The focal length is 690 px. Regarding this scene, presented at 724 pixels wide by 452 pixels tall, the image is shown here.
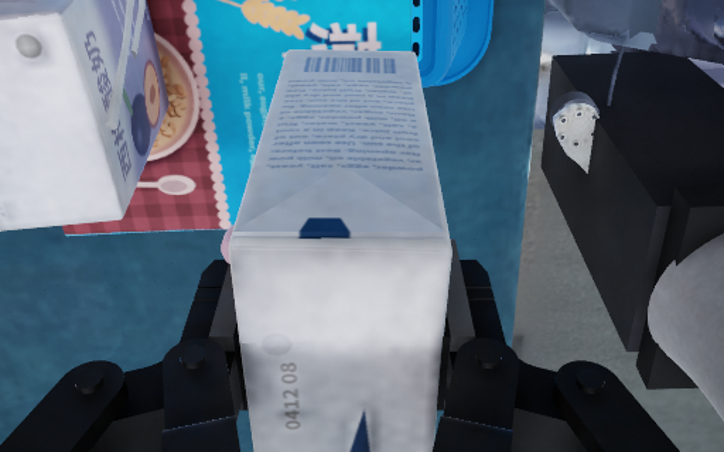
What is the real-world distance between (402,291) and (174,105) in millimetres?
188

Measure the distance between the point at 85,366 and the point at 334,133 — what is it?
0.244 feet

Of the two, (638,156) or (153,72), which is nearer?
(153,72)

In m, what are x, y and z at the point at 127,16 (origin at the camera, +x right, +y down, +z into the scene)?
(-0.077, -0.069, 0.229)

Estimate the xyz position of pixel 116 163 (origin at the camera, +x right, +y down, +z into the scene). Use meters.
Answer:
(-0.074, -0.019, 0.210)

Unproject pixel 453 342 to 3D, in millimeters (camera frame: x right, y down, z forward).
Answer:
(19, 24, 141)

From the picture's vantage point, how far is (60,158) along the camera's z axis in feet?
0.663

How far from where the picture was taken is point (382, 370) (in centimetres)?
14.4

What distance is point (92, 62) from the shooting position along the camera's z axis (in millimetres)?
197

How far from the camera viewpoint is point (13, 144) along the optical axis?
0.198 m

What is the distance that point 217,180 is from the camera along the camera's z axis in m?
0.307

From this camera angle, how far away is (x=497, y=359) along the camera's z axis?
0.431 ft

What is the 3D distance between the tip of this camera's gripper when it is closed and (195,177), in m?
0.155

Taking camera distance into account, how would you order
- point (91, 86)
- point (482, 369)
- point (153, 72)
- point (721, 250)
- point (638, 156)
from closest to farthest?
point (482, 369) → point (91, 86) → point (153, 72) → point (721, 250) → point (638, 156)

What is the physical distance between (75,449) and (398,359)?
62 millimetres

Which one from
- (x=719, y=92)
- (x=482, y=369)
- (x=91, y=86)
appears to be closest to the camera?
(x=482, y=369)

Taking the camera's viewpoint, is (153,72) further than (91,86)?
Yes

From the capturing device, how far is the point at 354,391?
0.148 m

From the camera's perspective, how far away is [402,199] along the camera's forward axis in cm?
14.0

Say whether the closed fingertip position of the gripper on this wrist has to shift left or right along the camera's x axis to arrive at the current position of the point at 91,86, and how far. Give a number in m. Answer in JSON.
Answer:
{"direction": "left", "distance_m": 0.072}

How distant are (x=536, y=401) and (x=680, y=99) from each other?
2.004 ft

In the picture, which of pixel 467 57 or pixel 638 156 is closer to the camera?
pixel 467 57

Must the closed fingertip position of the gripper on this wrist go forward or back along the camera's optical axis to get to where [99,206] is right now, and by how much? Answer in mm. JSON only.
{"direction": "forward", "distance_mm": 39}

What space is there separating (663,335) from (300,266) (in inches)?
17.74

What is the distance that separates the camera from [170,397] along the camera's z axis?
4.94 inches

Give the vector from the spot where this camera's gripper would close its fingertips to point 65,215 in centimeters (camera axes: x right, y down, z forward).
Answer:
(-8.6, -1.7, 4.0)

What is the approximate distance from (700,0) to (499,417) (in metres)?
0.513
